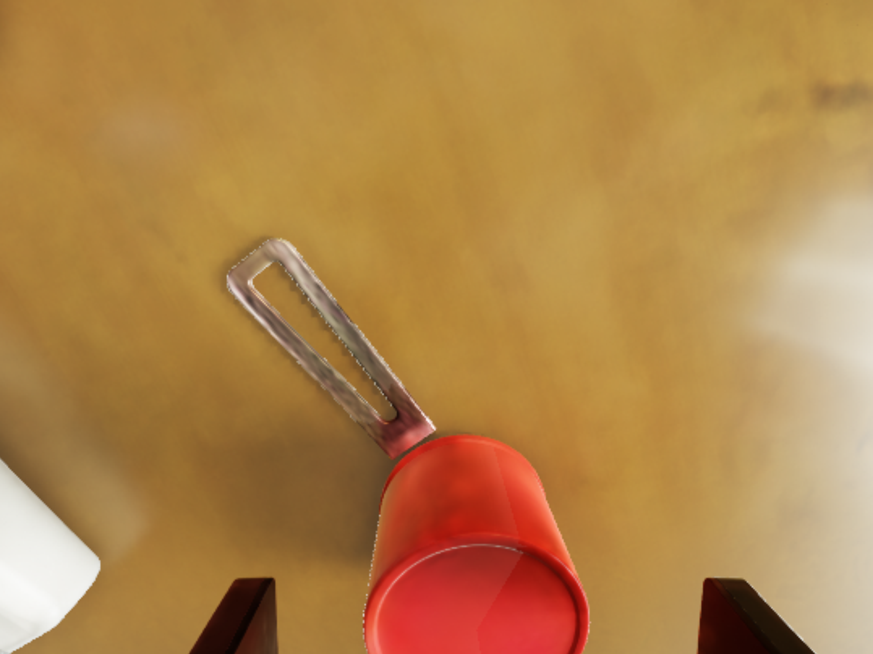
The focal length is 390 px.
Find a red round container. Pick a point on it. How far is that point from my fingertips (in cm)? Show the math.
Where the fingertips would meet: pixel (478, 579), depth ≈ 8.6 cm
Red round container: pixel (465, 509), depth ≈ 8.7 cm
Forward = object depth - fingertip depth = 8.7 - 8.6 = 0.1 cm
Right of the fingertips ≈ -0.3 cm
Down from the fingertips ≈ -1.5 cm
Straight-line distance = √(forward² + right² + down²) = √(0.1² + (-0.3)² + (-1.5)²) = 1.5 cm
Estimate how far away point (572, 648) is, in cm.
8.7
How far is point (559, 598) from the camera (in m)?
0.08
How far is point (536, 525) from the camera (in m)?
0.09
